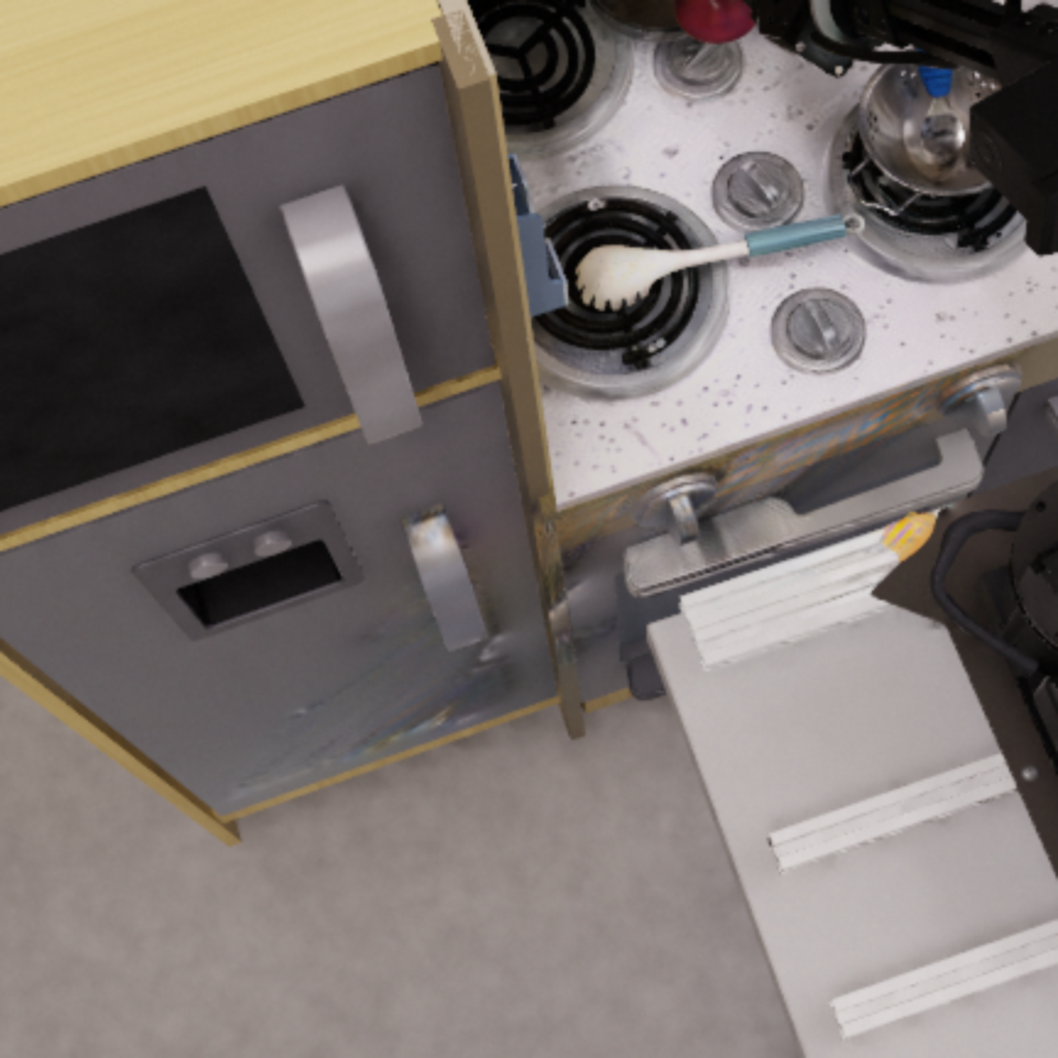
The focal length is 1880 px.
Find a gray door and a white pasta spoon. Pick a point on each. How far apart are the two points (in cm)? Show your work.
Gray door: at (192, 618), depth ≈ 105.3 cm
White pasta spoon: at (625, 275), depth ≈ 105.6 cm
Offset in the image plane ≈ 31.0 cm
Depth offset = 105.6 − 105.3 = 0.3 cm
Straight-line distance = √(offset in the image plane² + depth offset²) = √(31.0² + 0.3²) = 31.0 cm
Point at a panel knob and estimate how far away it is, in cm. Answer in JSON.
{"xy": [980, 397], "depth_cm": 110.3}
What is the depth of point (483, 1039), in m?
1.55
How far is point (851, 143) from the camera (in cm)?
111.1
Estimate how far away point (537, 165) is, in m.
1.12
